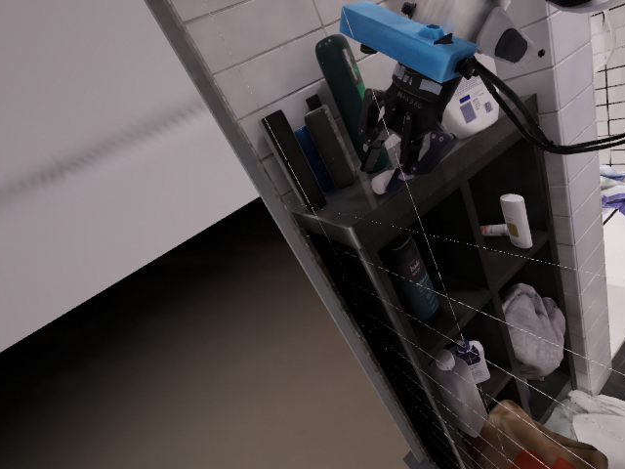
Is it the case that the small dark bottle at pixel x=329, y=131 lies farther from the camera than the spot at pixel x=363, y=234?
A) Yes B) No
A) Yes

Is it the case that the body wash bottle at pixel x=423, y=306 lies farther from the camera than the black bottle at pixel x=285, y=144?
A) No B) Yes
B) Yes

Is it the case that the white deodorant stick at pixel x=521, y=232 lies farther from the camera than the spot at pixel x=321, y=445?
A) Yes B) No
B) No

Is it the case that the spot at pixel x=299, y=99 lies farther from the camera than the spot at pixel x=582, y=391?
A) Yes B) No
B) No

Is it the case that the spot at pixel x=419, y=163 lies farther from the camera than the spot at pixel x=378, y=37?
A) No B) Yes
B) Yes

